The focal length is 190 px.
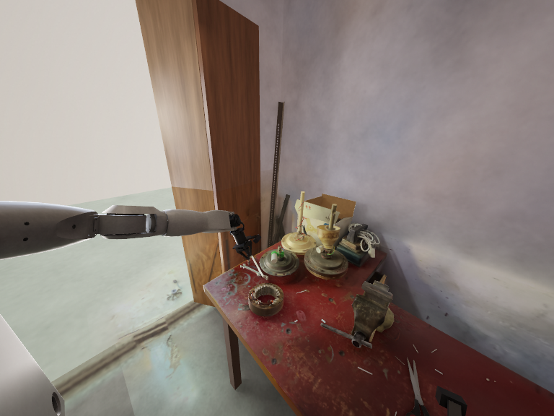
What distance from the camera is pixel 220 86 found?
106.5 cm

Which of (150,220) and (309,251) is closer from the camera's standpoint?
(150,220)

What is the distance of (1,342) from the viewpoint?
21.6cm

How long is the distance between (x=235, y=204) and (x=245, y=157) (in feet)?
1.14

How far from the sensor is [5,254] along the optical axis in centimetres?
34.3

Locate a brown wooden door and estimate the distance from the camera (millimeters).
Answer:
(230, 55), 1069 millimeters

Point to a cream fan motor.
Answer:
(294, 241)

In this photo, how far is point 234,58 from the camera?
109.1cm

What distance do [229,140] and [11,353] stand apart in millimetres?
1153

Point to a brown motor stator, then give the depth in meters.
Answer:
(271, 310), 0.713 meters

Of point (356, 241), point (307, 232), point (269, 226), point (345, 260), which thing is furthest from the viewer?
point (269, 226)

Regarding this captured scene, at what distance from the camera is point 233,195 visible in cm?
134.4

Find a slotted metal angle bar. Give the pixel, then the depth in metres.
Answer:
(280, 111), 1.520 metres

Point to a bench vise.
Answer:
[379, 320]

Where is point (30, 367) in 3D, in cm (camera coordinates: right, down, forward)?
(-33.0, 21.3, 25.1)

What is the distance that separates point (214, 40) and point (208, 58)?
0.10m

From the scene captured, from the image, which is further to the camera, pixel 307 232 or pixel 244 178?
pixel 244 178

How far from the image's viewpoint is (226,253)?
1.43 metres

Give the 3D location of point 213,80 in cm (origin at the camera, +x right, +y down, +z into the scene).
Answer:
(-34.6, -69.7, 102.7)

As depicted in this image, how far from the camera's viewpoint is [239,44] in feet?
3.61

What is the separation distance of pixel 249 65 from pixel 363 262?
1.38 meters

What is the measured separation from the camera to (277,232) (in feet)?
5.64
